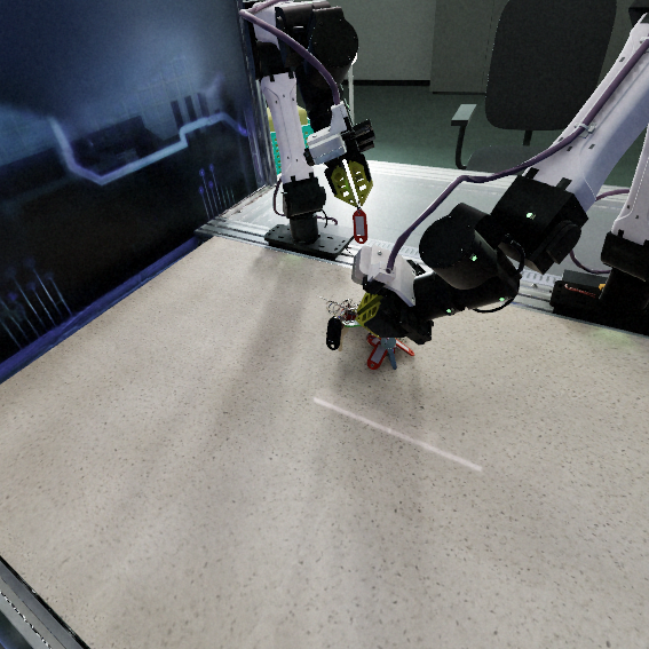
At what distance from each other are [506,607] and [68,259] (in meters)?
0.890

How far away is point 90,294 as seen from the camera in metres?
0.869

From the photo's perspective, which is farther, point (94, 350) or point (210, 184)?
point (210, 184)

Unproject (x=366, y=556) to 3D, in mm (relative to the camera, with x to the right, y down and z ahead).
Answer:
(44, 249, 450)

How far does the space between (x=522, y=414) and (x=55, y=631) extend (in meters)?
0.622

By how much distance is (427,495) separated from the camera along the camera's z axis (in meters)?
0.497

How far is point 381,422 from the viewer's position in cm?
57.8

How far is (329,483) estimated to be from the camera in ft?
1.693

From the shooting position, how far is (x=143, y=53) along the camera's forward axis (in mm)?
822

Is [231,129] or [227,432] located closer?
[227,432]

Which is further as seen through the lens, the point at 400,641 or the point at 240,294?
the point at 240,294

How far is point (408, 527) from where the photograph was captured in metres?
0.471

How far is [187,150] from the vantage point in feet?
3.225

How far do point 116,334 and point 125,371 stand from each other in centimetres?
11.2

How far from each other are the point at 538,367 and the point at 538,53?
190.1cm

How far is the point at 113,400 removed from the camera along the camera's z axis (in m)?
0.646

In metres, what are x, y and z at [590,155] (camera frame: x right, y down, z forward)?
(0.257, -0.165, 0.407)

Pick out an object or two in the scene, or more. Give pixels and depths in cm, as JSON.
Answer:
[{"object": "metal key plate", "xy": [335, 334], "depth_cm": 59.9}]
